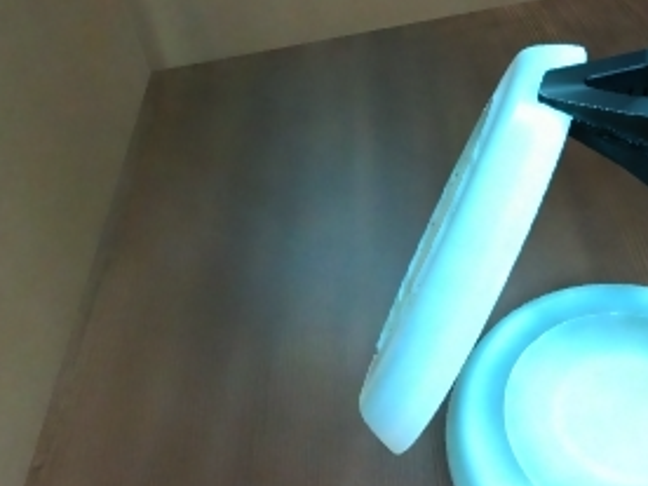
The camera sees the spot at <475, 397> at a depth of 379mm.
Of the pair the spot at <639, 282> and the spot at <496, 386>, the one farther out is the spot at <639, 282>.
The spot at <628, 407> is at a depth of 358mm.
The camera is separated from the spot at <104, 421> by 438mm.
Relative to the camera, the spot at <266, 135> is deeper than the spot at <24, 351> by 170mm.
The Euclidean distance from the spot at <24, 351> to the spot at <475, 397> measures 261mm.
